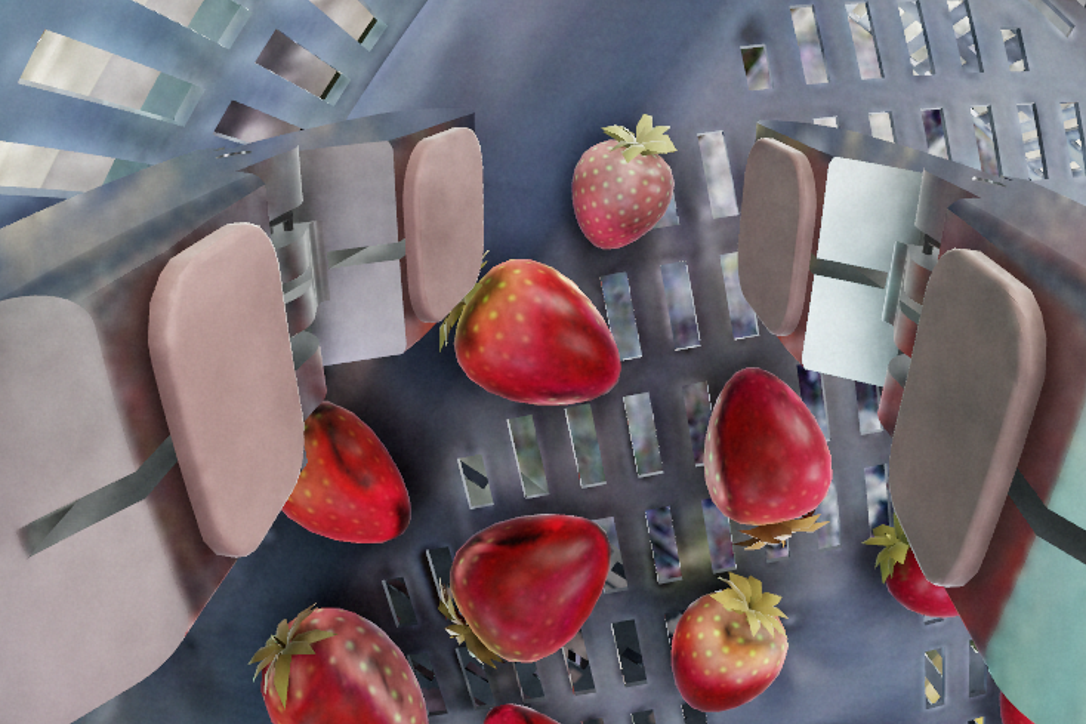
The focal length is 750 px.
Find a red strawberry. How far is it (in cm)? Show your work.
Pixel: (536, 314)
Opposite edges: (492, 392), (582, 293)
Apparent size = sqrt((582 - 492)^2 + (392 - 293)^2) = 134 px
Real size ≈ 2.8 cm
Distance = focal length * real size / apparent size = 750 * 2.8 / 134 = 15.7 cm
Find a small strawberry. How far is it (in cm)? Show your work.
Pixel: (614, 190)
Opposite edges: (572, 200), (669, 168)
Apparent size = sqrt((669 - 572)^2 + (200 - 168)^2) = 102 px
Real size ≈ 2.2 cm
Distance = focal length * real size / apparent size = 750 * 2.2 / 102 = 16.2 cm
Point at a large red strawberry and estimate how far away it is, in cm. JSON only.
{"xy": [363, 693], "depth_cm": 16.2}
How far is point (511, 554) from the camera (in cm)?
16.3
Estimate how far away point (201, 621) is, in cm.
19.2
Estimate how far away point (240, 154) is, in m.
0.084
